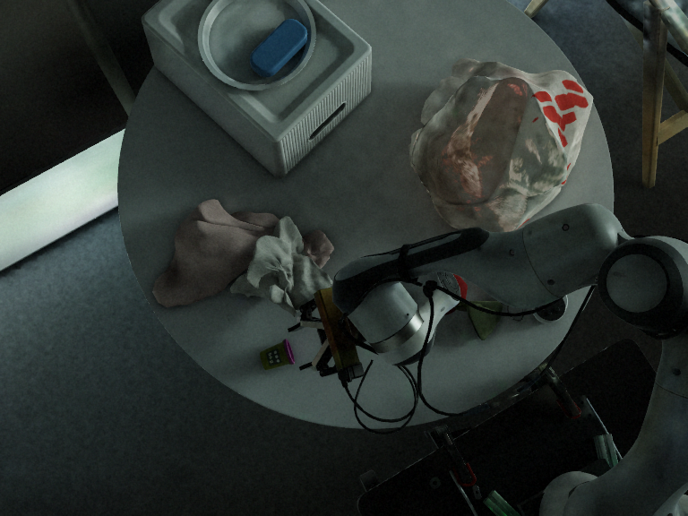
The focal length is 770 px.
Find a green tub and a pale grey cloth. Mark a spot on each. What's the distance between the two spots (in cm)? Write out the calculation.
Green tub: pixel (271, 353), depth ≈ 142.8 cm
Pale grey cloth: pixel (289, 270), depth ≈ 142.2 cm
Offset across the image ≈ 15.8 cm
Depth offset = 142.8 − 142.2 = 0.6 cm
Straight-line distance = √(offset across the image² + depth offset²) = √(15.8² + 0.6²) = 15.8 cm
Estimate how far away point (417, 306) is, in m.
1.187
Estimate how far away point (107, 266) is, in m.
2.257
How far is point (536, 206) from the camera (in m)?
1.475
